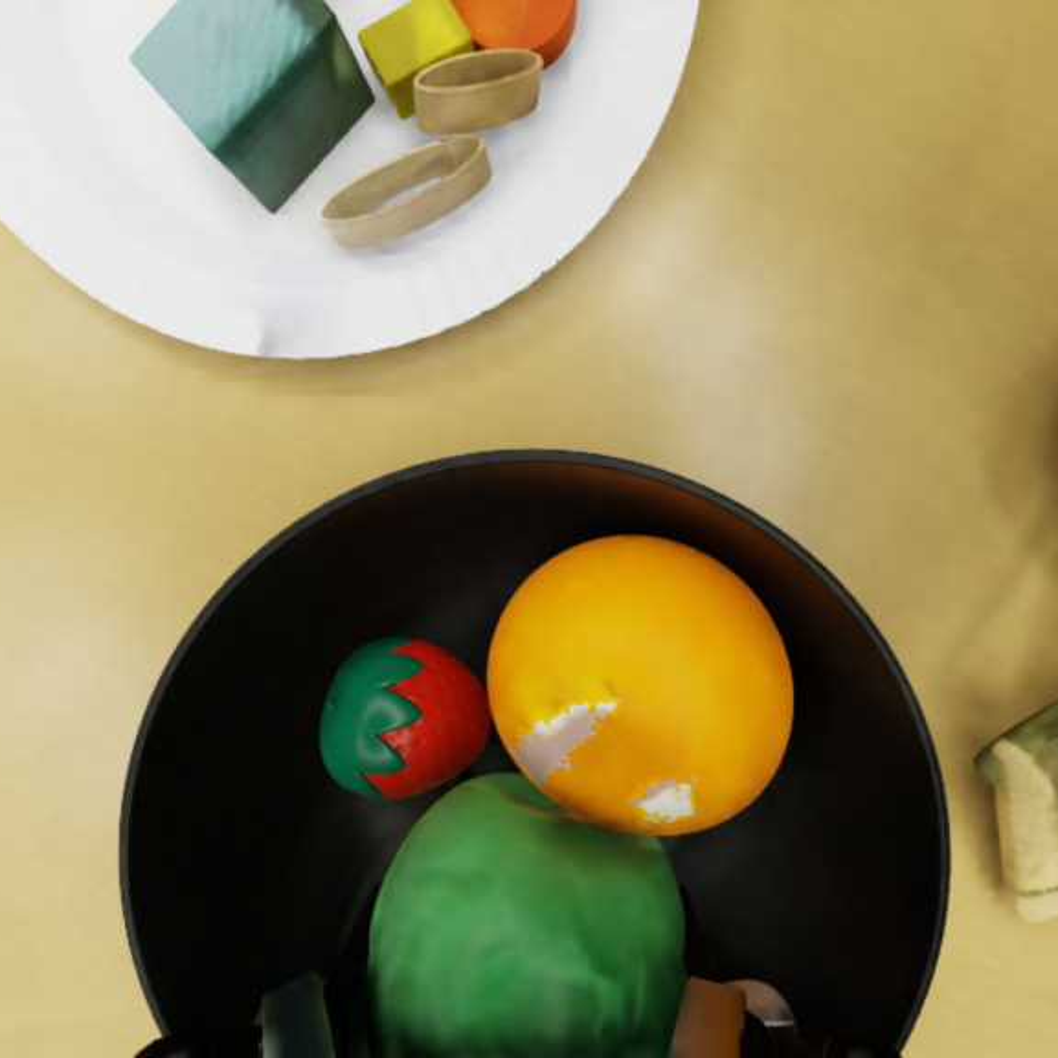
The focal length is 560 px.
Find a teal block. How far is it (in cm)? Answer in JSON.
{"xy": [283, 78], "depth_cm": 14.0}
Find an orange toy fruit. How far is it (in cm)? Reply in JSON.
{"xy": [594, 651], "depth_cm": 11.0}
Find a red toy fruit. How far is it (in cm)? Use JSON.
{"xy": [406, 708], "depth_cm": 13.4}
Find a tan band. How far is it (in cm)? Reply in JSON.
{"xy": [465, 100], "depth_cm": 14.9}
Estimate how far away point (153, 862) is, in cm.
12.0
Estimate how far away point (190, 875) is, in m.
0.129
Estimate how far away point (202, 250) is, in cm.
16.7
